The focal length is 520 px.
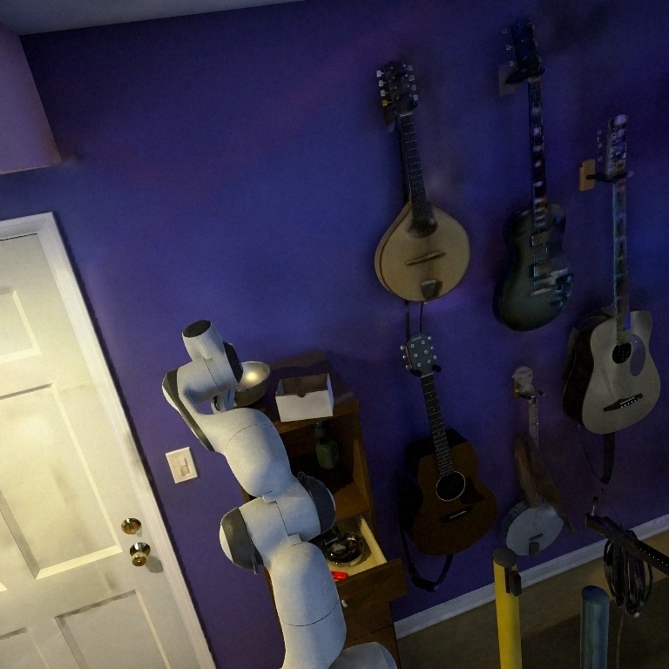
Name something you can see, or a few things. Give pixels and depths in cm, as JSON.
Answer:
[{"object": "barrier post", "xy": [506, 630], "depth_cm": 150.8}, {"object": "open box", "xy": [314, 404], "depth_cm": 136.7}, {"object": "mandolin", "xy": [424, 264], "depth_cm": 172.6}, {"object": "acoustic guitar", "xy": [444, 523], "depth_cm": 200.0}, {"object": "electric guitar", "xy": [530, 266], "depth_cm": 178.4}, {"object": "banjo", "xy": [545, 516], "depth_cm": 225.6}]

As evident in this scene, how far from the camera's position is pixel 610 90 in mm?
1828

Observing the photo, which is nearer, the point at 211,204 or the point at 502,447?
the point at 211,204

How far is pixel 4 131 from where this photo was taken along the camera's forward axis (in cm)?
99.7

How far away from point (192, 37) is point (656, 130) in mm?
1655

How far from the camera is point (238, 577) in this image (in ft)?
6.697

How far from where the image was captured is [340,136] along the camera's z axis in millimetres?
1617

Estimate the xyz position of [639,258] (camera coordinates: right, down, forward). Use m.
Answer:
(1.225, -0.306, 2.100)

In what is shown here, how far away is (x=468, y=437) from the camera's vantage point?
214.2 cm

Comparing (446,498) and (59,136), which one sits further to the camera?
(446,498)

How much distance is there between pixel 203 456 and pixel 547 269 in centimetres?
135.7

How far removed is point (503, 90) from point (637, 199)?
0.738 metres

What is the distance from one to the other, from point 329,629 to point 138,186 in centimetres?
124.1

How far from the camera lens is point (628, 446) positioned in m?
2.433

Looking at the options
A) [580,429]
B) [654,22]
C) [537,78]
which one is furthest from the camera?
[580,429]

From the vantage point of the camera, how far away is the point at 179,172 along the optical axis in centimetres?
152.1

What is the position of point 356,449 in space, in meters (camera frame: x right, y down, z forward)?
(0.066, 0.342, 1.550)

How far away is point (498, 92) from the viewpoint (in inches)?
67.58
